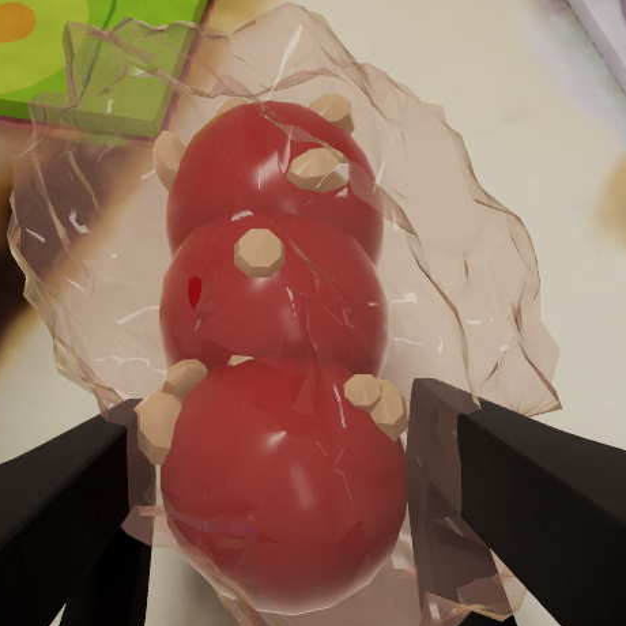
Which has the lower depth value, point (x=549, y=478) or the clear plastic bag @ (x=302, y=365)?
point (x=549, y=478)
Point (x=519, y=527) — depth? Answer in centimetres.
6.8 cm
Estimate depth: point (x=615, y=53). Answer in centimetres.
17.5 cm
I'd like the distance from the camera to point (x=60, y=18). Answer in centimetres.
17.3 cm
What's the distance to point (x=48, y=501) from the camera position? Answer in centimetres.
6.4 cm
